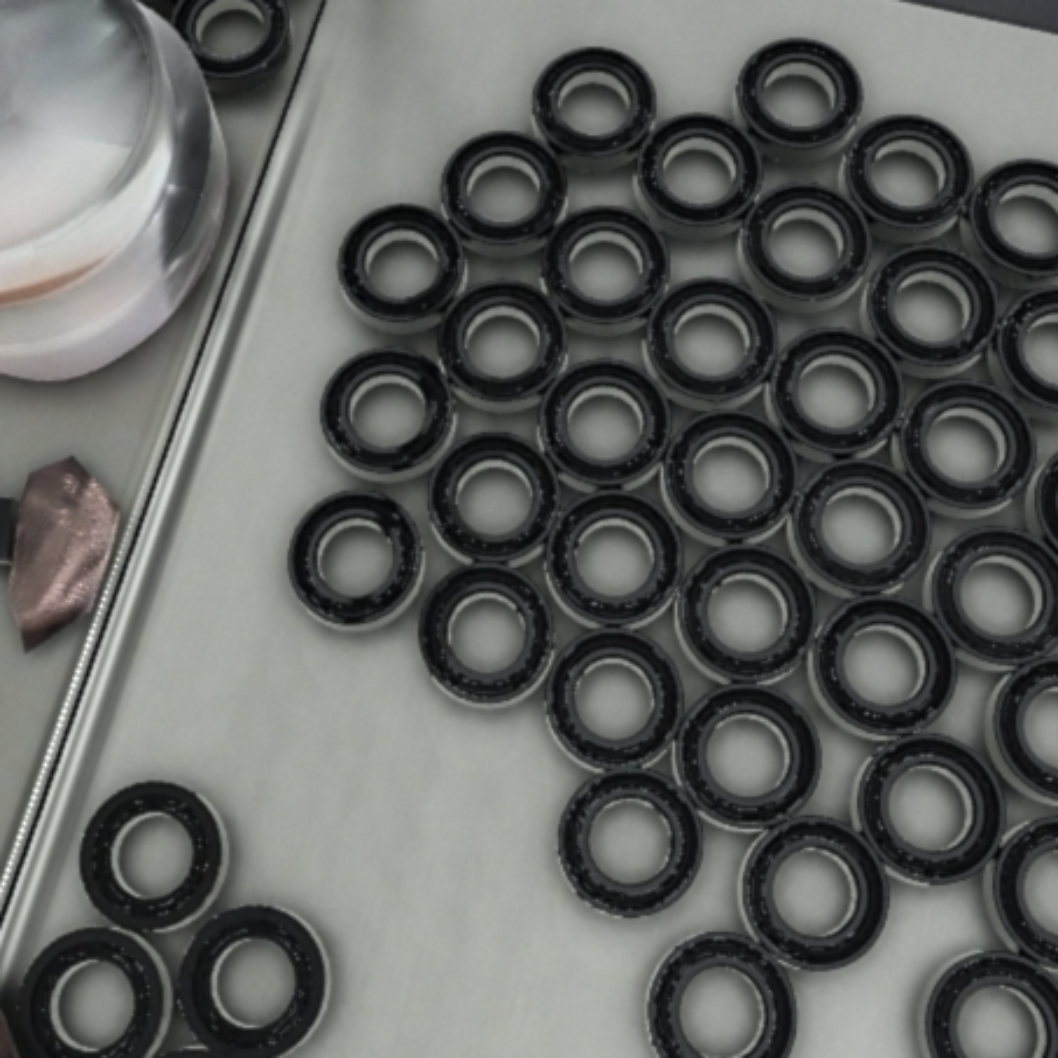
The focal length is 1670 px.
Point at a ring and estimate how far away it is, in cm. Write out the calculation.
Location: (1000, 412)
Edges: (920, 394), (1011, 498)
Span in pixels = √((1011 - 920)² + (498 - 394)²) = 138 px
Physical span ≈ 7.2 cm
Depth = focal length × physical span / span in pixels = 1670 × 7.2 / 138 = 87.1 cm
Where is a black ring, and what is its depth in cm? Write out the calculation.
Location: (145, 982)
Edges: (16, 1004), (172, 1004)
Span in pixels = 172 - 16 = 156 px
Physical span ≈ 7.6 cm
Depth = focal length × physical span / span in pixels = 1670 × 7.6 / 156 = 81.4 cm
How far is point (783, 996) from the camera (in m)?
0.81
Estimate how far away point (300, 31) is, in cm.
102.6
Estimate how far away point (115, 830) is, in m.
0.85
